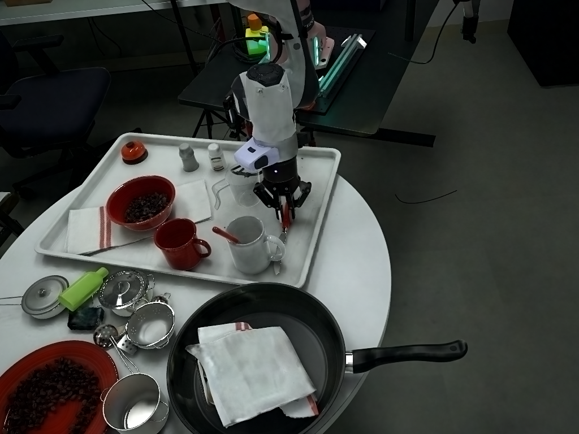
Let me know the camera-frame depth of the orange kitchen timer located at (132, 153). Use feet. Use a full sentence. The orange kitchen timer located at (132, 153) is at a depth of 4.3 feet.
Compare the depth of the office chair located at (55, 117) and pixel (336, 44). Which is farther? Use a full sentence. Between the office chair located at (55, 117) and pixel (336, 44), the one lying at greater depth is the office chair located at (55, 117).
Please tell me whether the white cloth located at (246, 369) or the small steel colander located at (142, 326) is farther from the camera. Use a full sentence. Of the pair the white cloth located at (246, 369) and the small steel colander located at (142, 326), the one farther out is the small steel colander.
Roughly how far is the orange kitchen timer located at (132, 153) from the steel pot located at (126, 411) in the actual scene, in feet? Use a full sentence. The straight-line distance between the orange kitchen timer located at (132, 153) and the steel pot located at (126, 411) is 2.3 feet.
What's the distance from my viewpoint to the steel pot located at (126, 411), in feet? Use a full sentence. The steel pot located at (126, 411) appears at a camera distance of 2.8 feet.
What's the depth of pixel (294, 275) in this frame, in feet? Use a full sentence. From the lens, pixel (294, 275) is about 3.3 feet away.
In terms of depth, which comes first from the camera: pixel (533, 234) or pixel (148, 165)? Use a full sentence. From the camera's viewpoint, the closer of pixel (533, 234) and pixel (148, 165) is pixel (148, 165).
